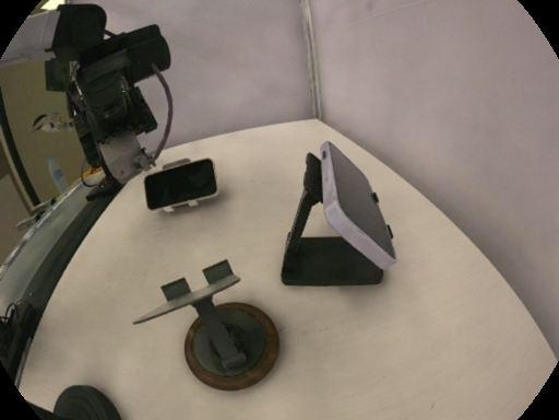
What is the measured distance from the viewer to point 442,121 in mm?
275

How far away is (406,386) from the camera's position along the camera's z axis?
0.119 m

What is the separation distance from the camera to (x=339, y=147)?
558 mm

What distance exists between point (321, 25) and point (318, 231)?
77.0 cm

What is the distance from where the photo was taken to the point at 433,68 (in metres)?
0.247

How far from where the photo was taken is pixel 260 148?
0.621 metres

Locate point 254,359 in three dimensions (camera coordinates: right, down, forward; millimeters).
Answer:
(-21, 129, 158)

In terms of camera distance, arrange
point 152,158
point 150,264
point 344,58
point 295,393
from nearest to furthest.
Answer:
point 295,393
point 152,158
point 150,264
point 344,58

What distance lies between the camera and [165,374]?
150 millimetres

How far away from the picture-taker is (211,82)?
769mm

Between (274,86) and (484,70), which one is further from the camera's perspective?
(274,86)

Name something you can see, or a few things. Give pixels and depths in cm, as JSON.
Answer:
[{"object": "water bottle", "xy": [61, 182], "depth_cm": 67.9}, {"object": "black folding phone stand", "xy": [328, 268], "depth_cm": 23.3}]

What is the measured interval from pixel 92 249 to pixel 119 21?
0.958 m

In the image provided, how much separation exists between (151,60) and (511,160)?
47.0cm

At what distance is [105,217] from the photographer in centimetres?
42.2

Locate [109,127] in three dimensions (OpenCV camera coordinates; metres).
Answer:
(-0.249, -0.121, 0.237)

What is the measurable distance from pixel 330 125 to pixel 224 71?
19.31 inches

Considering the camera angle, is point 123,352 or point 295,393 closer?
point 295,393
